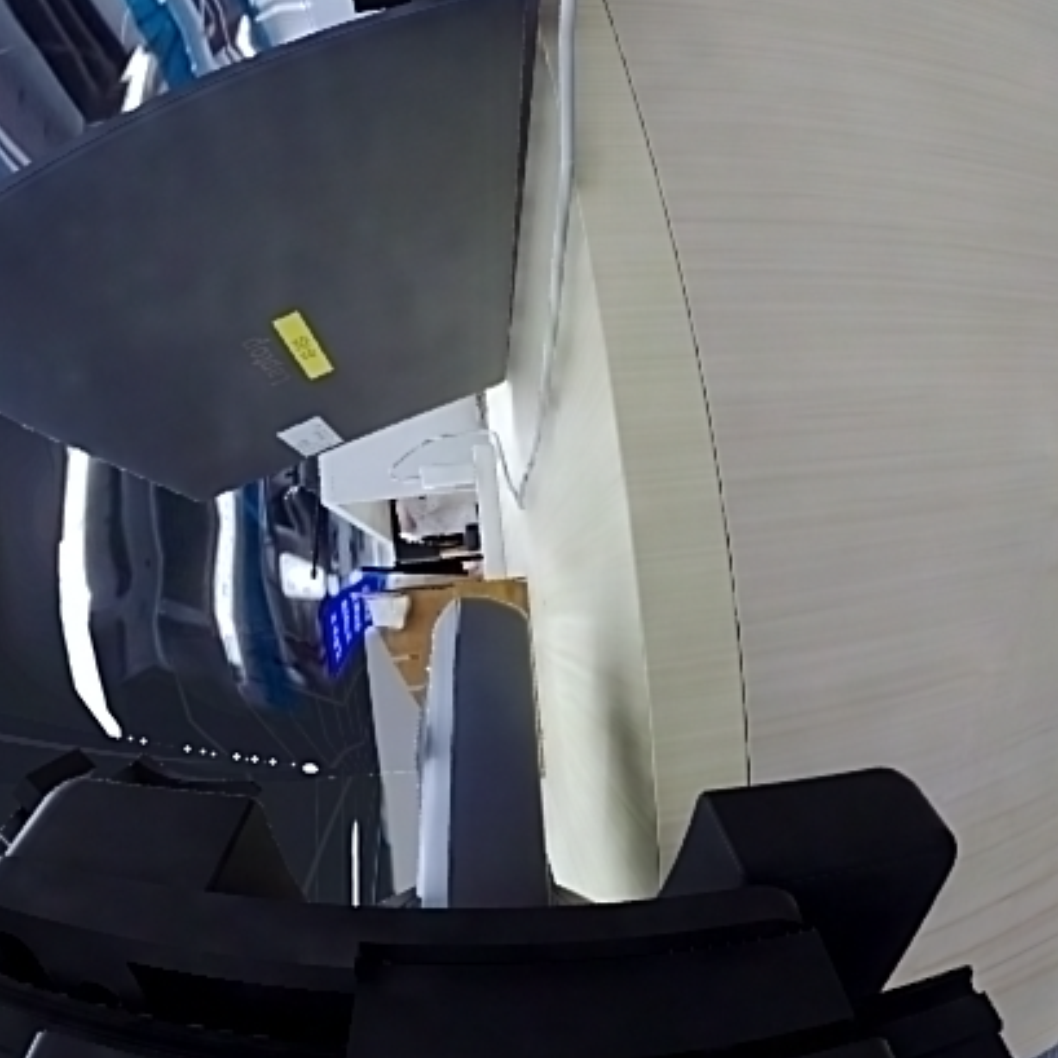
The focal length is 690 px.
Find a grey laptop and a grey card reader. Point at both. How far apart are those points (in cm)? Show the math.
Grey laptop: at (327, 231), depth ≈ 24.3 cm
Grey card reader: at (490, 798), depth ≈ 14.1 cm
Offset in the image plane ≈ 17.9 cm
Depth offset = 24.3 − 14.1 = 10.2 cm
Distance = √(offset in the image plane² + depth offset²) = √(17.9² + 10.2²) = 20.6 cm
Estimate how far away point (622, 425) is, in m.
0.17
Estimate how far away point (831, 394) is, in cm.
16.8
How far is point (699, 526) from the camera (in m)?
0.16
